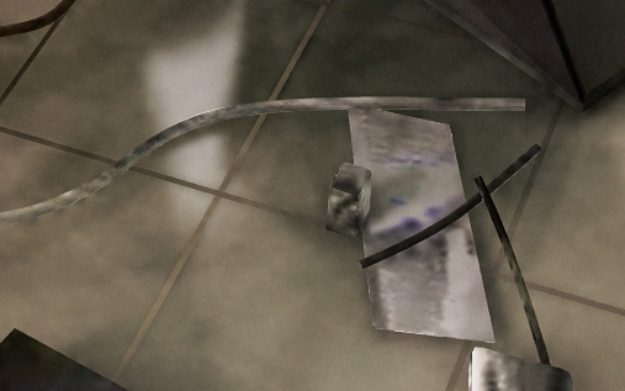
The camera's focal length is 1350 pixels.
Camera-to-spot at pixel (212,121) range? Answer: roughly 74.9 cm
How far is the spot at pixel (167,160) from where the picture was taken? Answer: roughly 73.9 cm
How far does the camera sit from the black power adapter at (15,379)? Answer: roughly 61.7 cm
